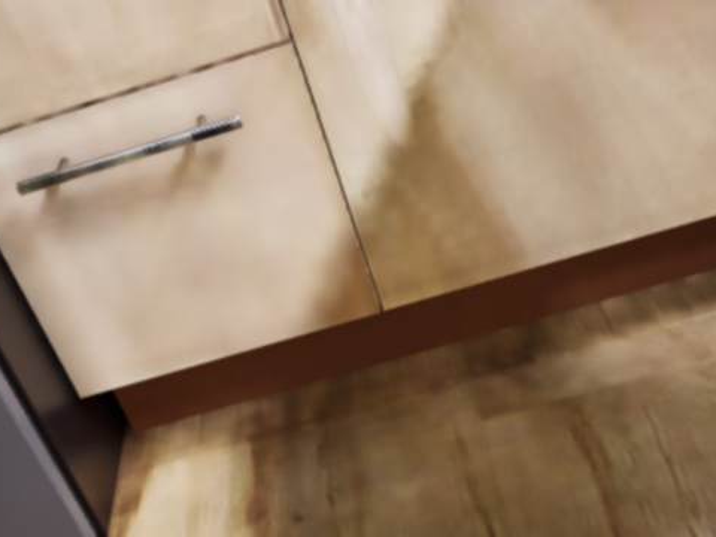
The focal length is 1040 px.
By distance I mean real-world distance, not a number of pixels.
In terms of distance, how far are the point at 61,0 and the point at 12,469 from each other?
0.415 metres

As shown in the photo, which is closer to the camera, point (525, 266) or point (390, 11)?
point (390, 11)

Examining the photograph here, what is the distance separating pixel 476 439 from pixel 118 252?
38.5 cm

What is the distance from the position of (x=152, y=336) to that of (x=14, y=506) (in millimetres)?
201

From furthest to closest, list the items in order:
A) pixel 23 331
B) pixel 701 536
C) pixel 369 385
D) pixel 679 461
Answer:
pixel 369 385 → pixel 23 331 → pixel 679 461 → pixel 701 536

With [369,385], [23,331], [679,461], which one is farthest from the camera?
[369,385]

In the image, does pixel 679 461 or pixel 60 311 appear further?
pixel 60 311

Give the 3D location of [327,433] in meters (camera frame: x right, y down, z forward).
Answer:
(-0.032, 0.171, 1.081)

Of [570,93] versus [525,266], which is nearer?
[570,93]

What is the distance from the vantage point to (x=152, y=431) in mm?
1169

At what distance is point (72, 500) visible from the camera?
3.203 feet

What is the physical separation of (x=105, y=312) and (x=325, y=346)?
0.840 ft

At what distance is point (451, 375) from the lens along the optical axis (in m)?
1.104

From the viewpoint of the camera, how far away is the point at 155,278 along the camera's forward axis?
3.218ft

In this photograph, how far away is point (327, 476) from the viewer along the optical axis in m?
1.026

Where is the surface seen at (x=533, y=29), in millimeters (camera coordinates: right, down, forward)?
(149, -204, 889)

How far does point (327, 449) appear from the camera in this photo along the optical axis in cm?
106.0

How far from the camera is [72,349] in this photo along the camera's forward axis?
1013 millimetres

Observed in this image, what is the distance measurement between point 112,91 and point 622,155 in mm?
459

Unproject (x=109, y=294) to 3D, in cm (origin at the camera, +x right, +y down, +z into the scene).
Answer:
(-23.6, 2.5, 98.6)

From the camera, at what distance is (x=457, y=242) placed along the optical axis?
38.93 inches

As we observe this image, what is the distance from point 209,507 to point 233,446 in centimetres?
8.7

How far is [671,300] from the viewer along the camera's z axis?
110.5 centimetres
